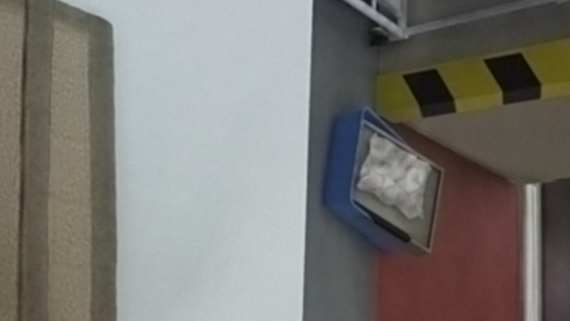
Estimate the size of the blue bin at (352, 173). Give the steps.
True size ≈ 23.6 cm
Edge pixels: (374, 242), (392, 129)
Apparent size = √((392 - 374)² + (242 - 129)²) = 114 px
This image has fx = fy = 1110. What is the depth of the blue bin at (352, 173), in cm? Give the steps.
Depth = focal length × true size / apparent size = 1110 × 23.6 / 114 = 229.8 cm
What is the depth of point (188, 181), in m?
0.556
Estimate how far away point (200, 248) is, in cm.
56.0
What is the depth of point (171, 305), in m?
0.539
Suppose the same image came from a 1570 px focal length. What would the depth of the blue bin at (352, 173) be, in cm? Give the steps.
Depth = focal length × true size / apparent size = 1570 × 23.6 / 114 = 325.0 cm
